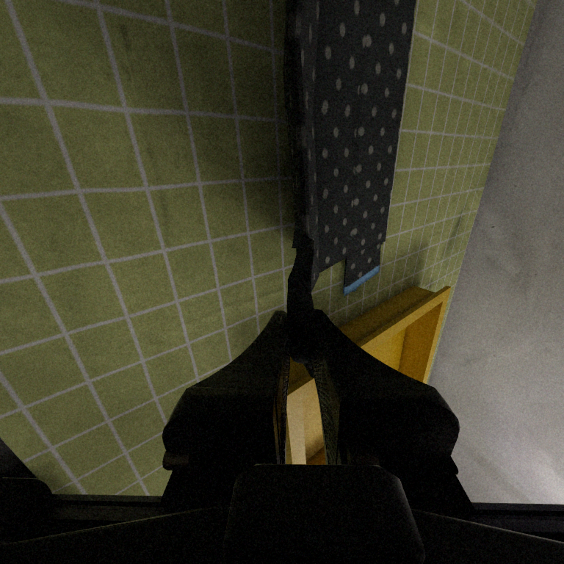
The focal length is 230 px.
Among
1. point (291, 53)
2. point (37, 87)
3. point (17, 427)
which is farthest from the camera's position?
point (17, 427)

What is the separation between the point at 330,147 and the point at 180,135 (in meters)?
0.137

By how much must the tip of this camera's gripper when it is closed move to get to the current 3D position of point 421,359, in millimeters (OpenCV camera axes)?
(289, 144, 381)

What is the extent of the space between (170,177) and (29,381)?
180 mm

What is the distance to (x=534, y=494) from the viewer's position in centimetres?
62.0

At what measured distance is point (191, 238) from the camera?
0.200 metres

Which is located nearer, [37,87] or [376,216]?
[37,87]

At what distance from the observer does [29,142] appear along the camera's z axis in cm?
13.3

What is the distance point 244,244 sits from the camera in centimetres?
23.1

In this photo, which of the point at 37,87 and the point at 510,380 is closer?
the point at 37,87

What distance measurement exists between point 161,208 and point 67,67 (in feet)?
0.279

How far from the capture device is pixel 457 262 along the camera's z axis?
0.574 meters

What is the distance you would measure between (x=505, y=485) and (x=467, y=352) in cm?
41.1

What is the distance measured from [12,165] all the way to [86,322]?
10.6 cm

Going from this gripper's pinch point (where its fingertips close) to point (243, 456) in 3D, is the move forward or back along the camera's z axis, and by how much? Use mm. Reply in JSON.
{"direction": "back", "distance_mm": 69}

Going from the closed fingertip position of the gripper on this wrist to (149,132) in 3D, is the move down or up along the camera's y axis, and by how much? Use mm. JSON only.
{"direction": "up", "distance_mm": 126}

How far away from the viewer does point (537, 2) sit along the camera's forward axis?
0.391 metres

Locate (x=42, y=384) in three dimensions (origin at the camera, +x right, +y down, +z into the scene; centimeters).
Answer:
(-17.8, 7.6, 17.3)

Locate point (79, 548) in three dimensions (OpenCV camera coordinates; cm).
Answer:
(-3.2, 4.2, 3.7)

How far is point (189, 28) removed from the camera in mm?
156

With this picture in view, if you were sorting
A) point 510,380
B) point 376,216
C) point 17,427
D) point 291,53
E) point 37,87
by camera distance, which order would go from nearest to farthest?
point 291,53 < point 37,87 < point 17,427 < point 376,216 < point 510,380

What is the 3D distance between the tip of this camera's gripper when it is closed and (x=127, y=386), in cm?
18.6

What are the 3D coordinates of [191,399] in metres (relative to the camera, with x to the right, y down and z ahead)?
(-0.020, 0.026, 0.051)

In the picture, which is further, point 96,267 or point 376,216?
point 376,216

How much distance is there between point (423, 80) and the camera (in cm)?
29.9

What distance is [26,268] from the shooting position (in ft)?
0.487

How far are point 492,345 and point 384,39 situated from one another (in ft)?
2.282
